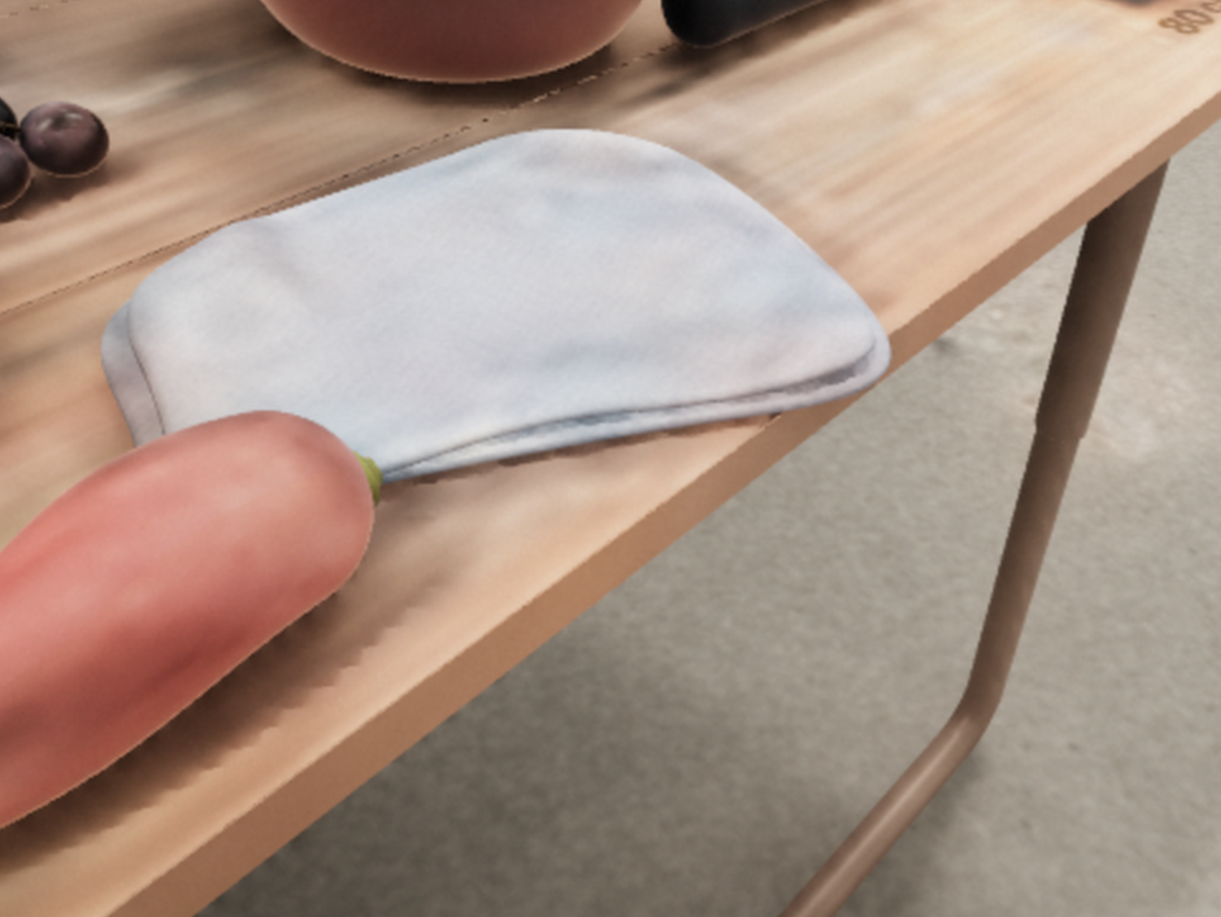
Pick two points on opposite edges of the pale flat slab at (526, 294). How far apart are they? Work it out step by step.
Physical span ≈ 15.0 cm
Edge pixels: (104, 371), (805, 244)
Apparent span = √((805 − 104)² + (371 − 244)²) = 712 px
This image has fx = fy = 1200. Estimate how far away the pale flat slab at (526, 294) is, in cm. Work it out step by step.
Depth = focal length × physical span ÷ apparent span = 1200 × 15.0 ÷ 712 = 25.3 cm
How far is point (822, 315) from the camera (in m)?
0.26
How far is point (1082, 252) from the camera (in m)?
0.51
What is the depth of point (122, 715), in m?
0.16
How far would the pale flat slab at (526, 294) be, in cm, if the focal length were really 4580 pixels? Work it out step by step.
Depth = focal length × physical span ÷ apparent span = 4580 × 15.0 ÷ 712 = 96.5 cm
